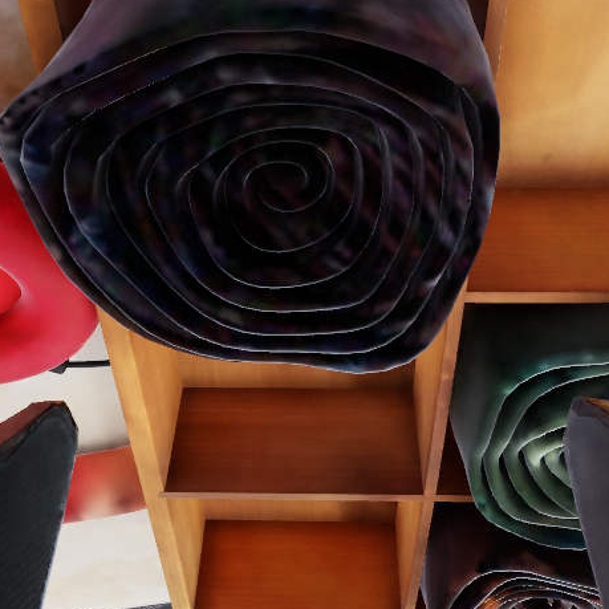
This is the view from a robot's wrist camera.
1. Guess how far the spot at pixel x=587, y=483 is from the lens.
13.8 centimeters
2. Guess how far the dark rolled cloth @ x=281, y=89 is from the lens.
14.0 centimeters
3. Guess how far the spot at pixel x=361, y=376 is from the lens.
28.5 centimeters
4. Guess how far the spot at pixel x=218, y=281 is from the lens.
16.7 centimeters
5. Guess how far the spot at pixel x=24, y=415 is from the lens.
13.4 centimeters
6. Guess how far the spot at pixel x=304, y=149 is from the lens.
15.6 centimeters
